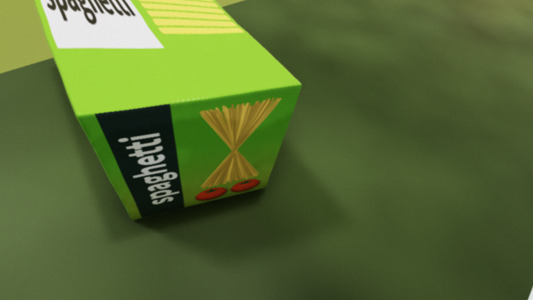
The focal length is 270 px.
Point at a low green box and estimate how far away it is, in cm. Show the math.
Pixel: (149, 38)
Edge pixels: (66, 92), (240, 26)
Size in the image = sqrt((240 - 66)**2 + (92 - 26)**2) = 186 px
Actual size ~ 5.6 cm
Distance = focal length * actual size / size in the image = 270 * 5.6 / 186 = 8.1 cm
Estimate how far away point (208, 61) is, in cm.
8.0
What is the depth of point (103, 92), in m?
0.07
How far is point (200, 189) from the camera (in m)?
0.11
